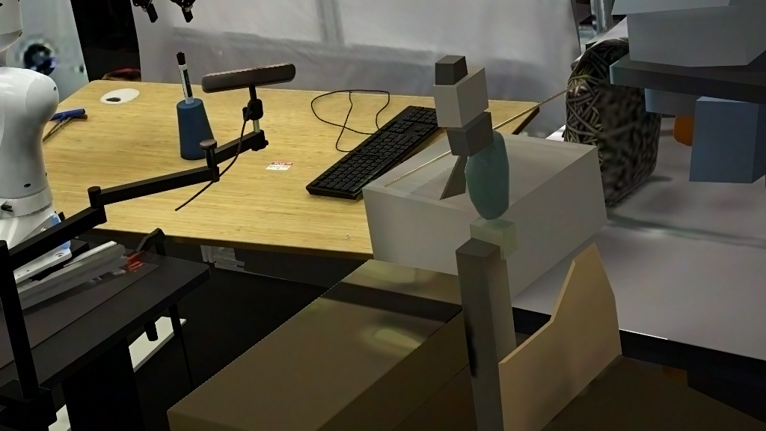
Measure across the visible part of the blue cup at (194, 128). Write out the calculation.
Physical span ≈ 7.2 cm
Edges: (178, 130), (210, 127)
Apparent span = √((210 − 178)² + (130 − 127)²) = 32 px
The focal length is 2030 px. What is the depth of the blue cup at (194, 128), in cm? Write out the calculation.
Depth = focal length × physical span ÷ apparent span = 2030 × 7.2 ÷ 32 = 456.8 cm
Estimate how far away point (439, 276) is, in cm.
347.3
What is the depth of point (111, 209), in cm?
437.9
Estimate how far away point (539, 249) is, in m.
3.51
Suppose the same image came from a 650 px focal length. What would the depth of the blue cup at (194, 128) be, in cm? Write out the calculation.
Depth = focal length × physical span ÷ apparent span = 650 × 7.2 ÷ 32 = 146.2 cm
